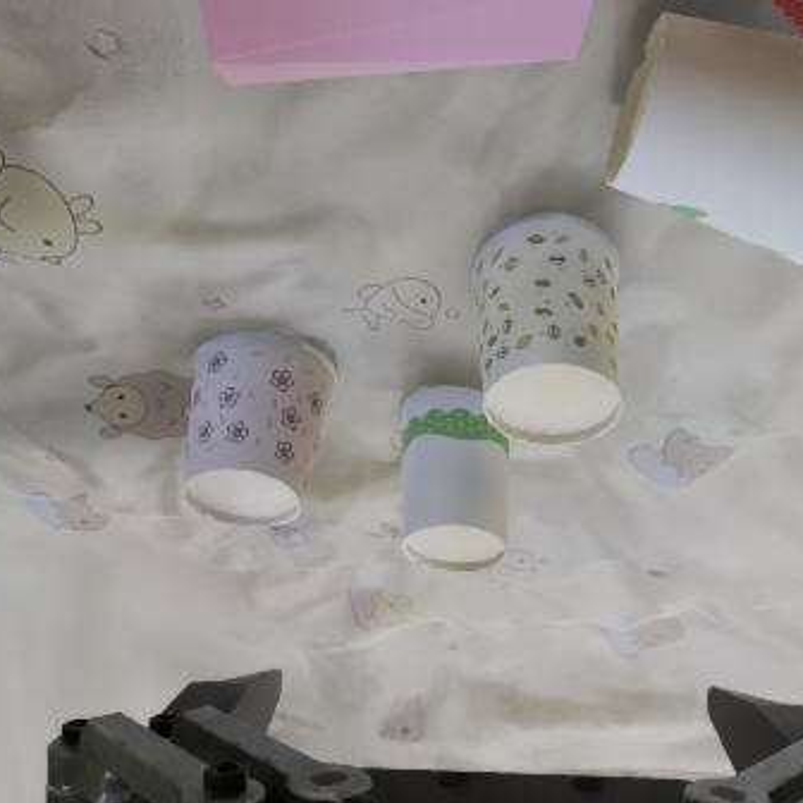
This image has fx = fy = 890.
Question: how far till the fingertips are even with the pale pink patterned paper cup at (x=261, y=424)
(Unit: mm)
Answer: 173 millimetres.

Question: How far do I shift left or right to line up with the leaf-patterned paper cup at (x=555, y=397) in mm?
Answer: Right 29 millimetres.

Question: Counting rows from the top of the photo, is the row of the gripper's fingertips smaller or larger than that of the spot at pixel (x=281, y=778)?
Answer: Smaller.

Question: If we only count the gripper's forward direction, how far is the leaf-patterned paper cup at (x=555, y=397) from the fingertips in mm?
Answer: 120 millimetres.

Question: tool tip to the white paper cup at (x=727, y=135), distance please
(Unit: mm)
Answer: 166 millimetres.

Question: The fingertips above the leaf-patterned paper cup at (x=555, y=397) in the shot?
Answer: No.

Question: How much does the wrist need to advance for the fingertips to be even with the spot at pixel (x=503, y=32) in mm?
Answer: 12 millimetres.

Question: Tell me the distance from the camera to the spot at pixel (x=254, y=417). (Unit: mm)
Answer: 397 millimetres.

